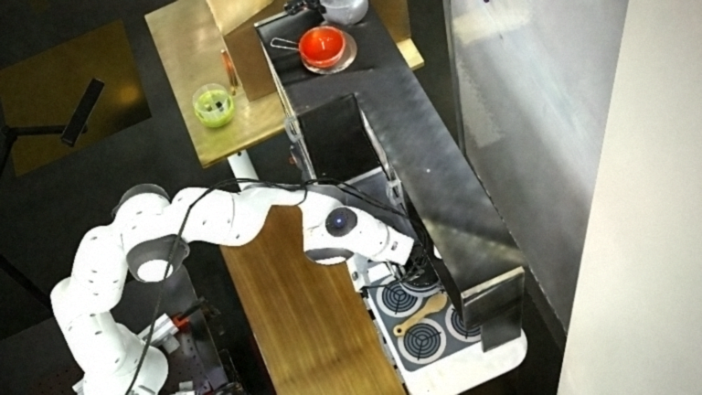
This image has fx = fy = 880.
range to the orange bowl at [316, 40]:
2.14 m
d(the orange bowl at [316, 40], the large grey pot at [340, 19]):
0.08 m
Euclidean the round green dish at [227, 117]–the wooden utensil at [436, 299]:
0.96 m
deeper of the wooden utensil and the round green dish at [227, 117]:
the round green dish
the orange bowl at [316, 40] width (real):
0.11 m
